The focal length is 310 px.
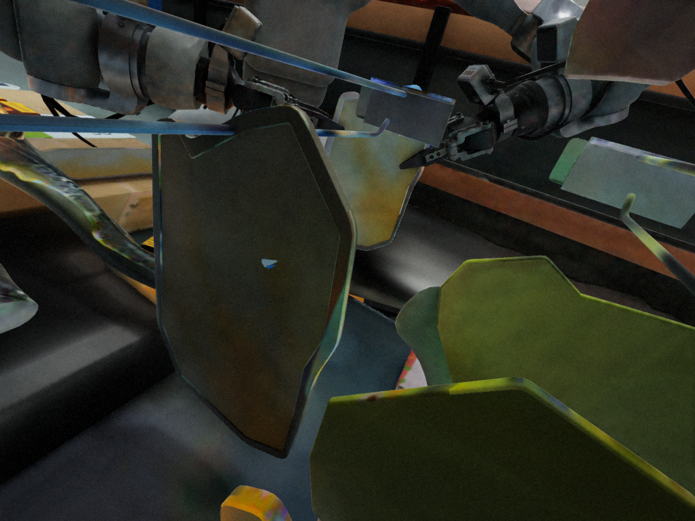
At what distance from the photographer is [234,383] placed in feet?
0.71

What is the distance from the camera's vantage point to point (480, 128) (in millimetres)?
395

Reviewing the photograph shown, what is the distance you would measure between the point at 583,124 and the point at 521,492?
0.52 m

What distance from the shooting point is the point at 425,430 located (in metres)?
0.09

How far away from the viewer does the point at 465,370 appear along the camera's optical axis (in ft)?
0.62

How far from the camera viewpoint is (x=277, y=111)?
0.12m

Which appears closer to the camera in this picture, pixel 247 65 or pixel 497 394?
pixel 497 394

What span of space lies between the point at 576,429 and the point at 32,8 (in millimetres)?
463

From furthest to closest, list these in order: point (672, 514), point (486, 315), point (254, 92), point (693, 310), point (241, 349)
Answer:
point (693, 310) → point (254, 92) → point (241, 349) → point (486, 315) → point (672, 514)

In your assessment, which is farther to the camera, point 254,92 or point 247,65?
point 247,65

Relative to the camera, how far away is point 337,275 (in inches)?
5.36

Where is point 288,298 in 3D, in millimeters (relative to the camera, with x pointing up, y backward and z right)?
(-19, -159, -30)

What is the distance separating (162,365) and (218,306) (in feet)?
0.47

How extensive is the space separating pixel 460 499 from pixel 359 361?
286mm

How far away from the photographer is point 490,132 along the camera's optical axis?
0.39 metres

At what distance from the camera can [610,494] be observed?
0.227 feet

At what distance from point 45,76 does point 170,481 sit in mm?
392

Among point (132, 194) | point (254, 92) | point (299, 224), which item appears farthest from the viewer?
point (132, 194)

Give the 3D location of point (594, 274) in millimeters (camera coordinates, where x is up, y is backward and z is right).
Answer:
(-53, -1145, 908)

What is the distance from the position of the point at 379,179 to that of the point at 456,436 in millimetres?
389

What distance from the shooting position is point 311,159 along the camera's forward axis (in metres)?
0.12

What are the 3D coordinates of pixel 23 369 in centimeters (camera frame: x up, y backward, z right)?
(-7.3, -20.8, -21.6)

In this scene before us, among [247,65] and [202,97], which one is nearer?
[202,97]
